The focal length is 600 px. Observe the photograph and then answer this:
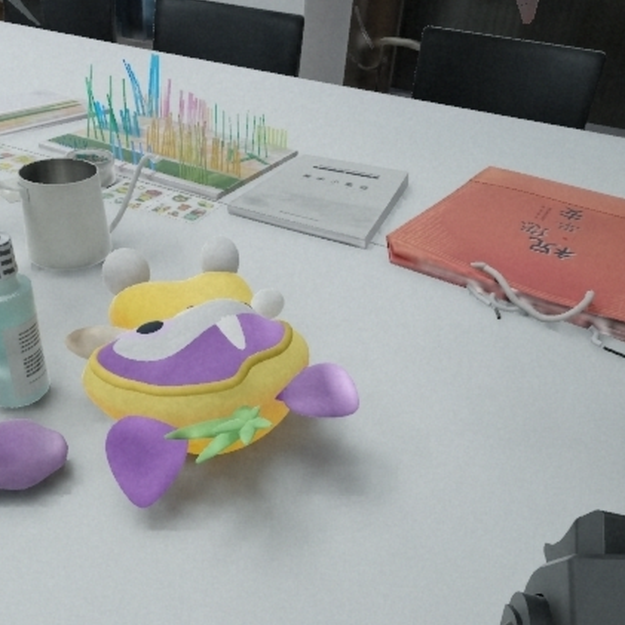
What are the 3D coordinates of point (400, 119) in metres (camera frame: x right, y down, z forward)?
(0.169, -0.376, 1.166)

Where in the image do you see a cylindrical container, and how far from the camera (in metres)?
(72, 211), 0.552 metres

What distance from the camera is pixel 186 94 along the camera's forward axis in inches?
46.57

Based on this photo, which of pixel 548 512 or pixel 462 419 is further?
pixel 462 419

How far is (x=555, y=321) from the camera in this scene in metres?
0.571

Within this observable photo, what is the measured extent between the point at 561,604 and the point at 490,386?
31.6 centimetres

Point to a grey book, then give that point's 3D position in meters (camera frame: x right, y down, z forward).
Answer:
(324, 183), at (0.016, -0.175, 0.809)

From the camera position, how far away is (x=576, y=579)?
0.595 feet

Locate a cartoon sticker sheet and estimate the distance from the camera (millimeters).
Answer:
[6, 158], 808 millimeters

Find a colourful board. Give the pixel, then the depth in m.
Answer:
[224,172], 0.816 m

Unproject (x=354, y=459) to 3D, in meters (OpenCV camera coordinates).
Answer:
(0.028, 0.099, 0.412)

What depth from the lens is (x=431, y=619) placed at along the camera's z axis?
323 millimetres

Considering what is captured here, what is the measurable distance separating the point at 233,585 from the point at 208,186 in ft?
1.799

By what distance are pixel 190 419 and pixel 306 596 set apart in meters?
0.114

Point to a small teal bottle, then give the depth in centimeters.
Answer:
[17,331], 39.0 centimeters

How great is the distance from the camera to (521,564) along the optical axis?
0.356m

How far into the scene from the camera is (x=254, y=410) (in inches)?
13.49

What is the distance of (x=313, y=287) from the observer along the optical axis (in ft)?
1.968

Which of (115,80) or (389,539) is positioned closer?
(389,539)

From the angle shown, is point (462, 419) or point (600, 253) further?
point (600, 253)

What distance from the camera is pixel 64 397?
0.436 meters

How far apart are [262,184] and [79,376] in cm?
41.2

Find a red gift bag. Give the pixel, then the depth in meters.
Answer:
(555,235), 0.724 meters
